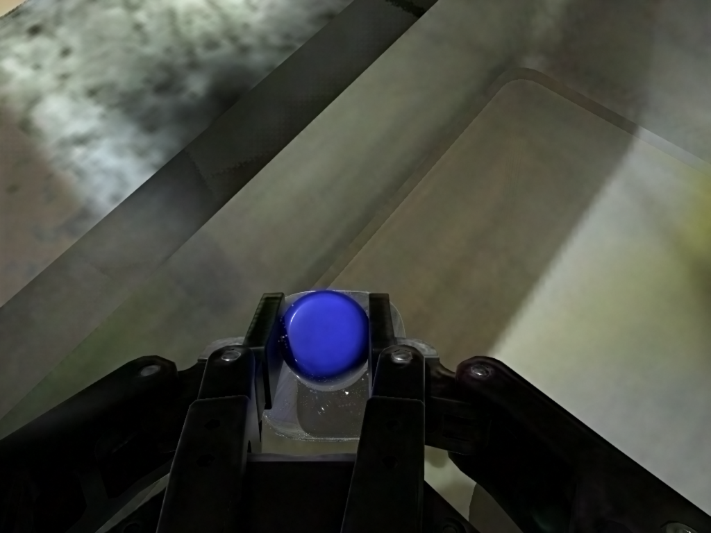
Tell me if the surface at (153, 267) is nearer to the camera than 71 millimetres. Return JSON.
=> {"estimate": false}
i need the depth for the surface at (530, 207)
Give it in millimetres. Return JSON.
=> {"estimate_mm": 378}
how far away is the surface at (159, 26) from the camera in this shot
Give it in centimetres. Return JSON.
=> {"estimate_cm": 15.5}
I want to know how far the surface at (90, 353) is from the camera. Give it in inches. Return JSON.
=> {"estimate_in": 6.8}
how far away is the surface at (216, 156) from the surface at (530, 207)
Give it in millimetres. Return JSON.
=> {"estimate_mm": 299}
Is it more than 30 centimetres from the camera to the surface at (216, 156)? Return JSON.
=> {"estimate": false}
